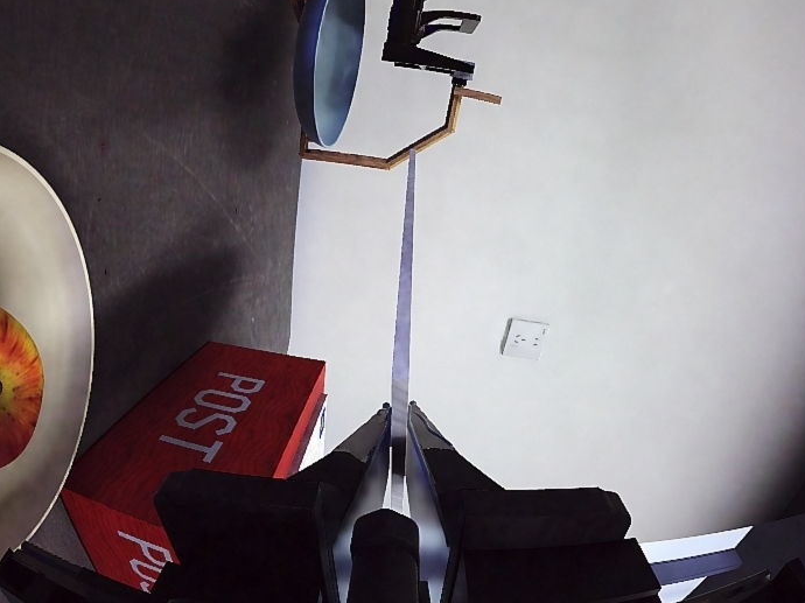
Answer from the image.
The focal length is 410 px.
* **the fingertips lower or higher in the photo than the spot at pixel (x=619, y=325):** lower
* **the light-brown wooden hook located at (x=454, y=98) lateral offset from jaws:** 45 millimetres right
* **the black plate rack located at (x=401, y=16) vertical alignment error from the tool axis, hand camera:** 225 millimetres up
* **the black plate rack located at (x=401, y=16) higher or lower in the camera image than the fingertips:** higher
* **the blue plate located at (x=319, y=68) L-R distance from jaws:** 89 millimetres left
